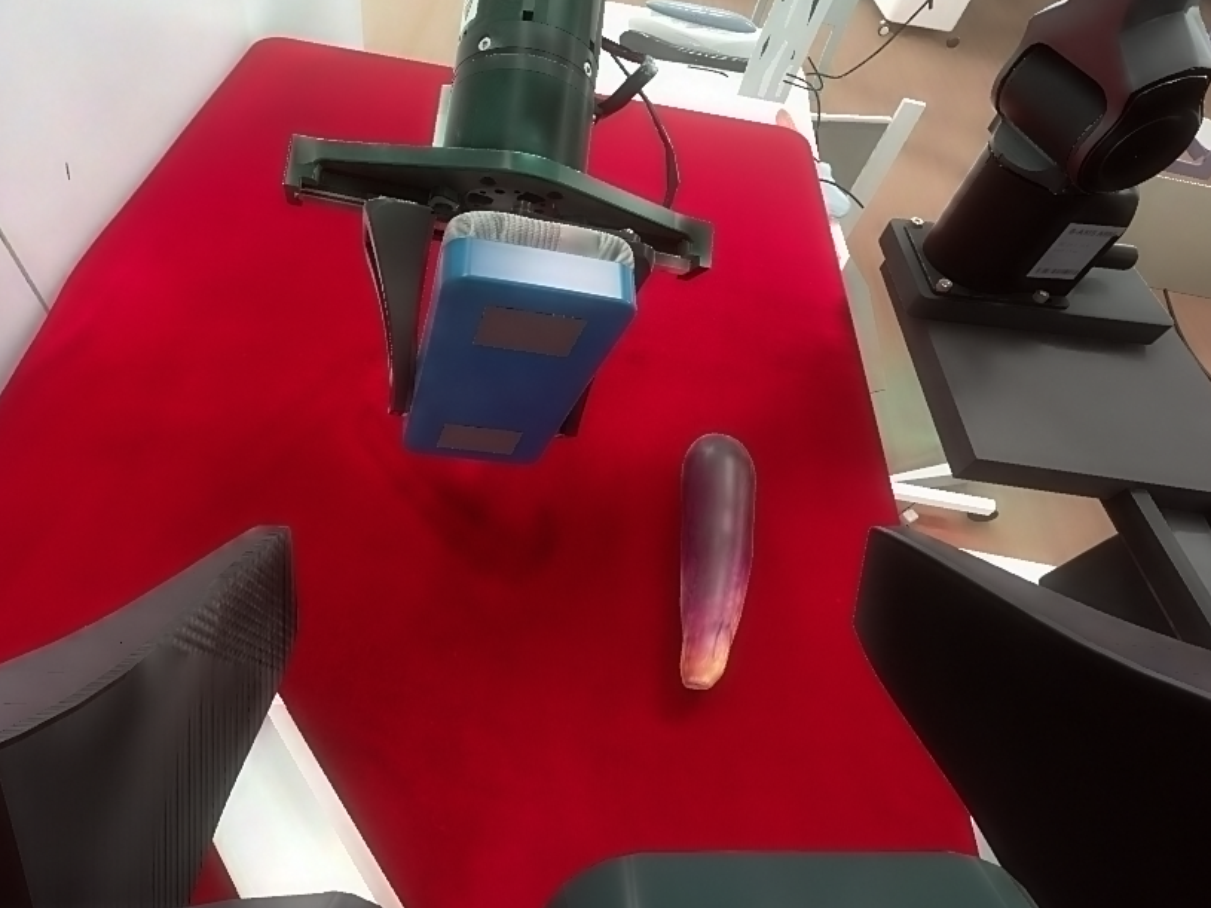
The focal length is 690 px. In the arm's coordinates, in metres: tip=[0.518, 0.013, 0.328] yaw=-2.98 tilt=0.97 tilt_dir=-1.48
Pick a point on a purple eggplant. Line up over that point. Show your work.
Purple eggplant: at (730, 465)
Where the gripper would land: (477, 796)
Offset right in the picture: about 0.144 m
Offset up in the picture: about 0.165 m
Picture right, in the arm's axes = (cos(yaw), sin(yaw)) = (cos(-2.98), sin(-2.98)) = (-0.987, -0.161)
Picture up, in the arm's axes = (-sin(yaw), cos(yaw)) = (0.161, -0.987)
Move = offset right * picture right + offset up * picture up = 0.144 * (-0.987, -0.161) + 0.165 * (0.161, -0.987) = (-0.116, -0.186) m
New position = tip + move = (0.518, 0.013) + (-0.116, -0.186) = (0.402, -0.173) m
Length of the move = sqrt((-0.116)^2 + (-0.186)^2) = 0.219 m
Lined up to begin with (within 0.02 m)? 0.219 >= 0.02, so no
